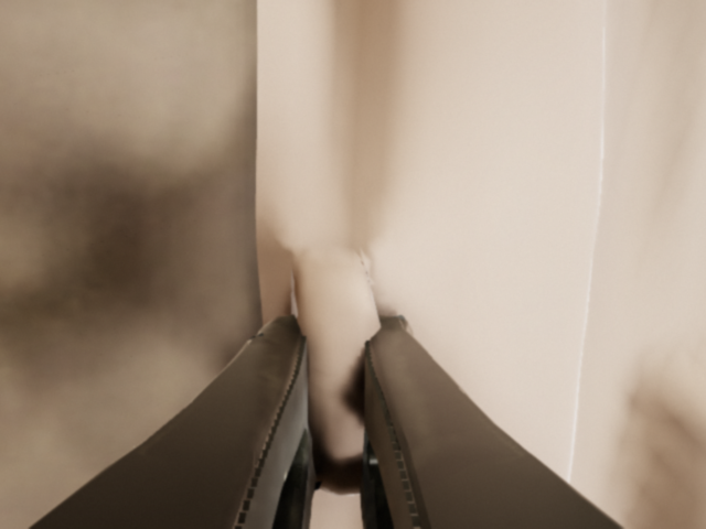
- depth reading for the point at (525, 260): 75 millimeters
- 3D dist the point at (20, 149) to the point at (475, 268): 61 millimeters
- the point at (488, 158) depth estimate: 69 millimeters
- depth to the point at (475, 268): 74 millimeters
